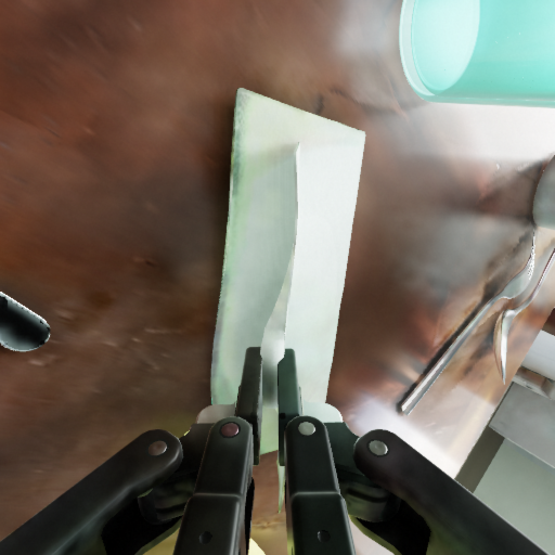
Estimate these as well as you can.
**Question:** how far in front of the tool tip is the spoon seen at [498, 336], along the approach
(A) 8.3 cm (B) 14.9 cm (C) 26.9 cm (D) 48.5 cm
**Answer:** B

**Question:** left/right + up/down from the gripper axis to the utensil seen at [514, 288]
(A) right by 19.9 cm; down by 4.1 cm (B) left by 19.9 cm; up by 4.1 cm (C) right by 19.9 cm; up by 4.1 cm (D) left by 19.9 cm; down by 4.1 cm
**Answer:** A

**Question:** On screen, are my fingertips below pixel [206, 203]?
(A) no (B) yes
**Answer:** B

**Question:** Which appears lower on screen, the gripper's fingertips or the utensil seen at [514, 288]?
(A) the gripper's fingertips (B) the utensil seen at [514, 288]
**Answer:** A

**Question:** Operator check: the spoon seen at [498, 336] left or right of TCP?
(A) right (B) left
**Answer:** A

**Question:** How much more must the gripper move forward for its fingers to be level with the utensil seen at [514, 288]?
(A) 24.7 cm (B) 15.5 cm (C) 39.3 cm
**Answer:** B

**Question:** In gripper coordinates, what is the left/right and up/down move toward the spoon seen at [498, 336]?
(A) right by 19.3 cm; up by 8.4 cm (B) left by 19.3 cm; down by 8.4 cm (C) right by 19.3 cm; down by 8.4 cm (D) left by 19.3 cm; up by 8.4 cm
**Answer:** C

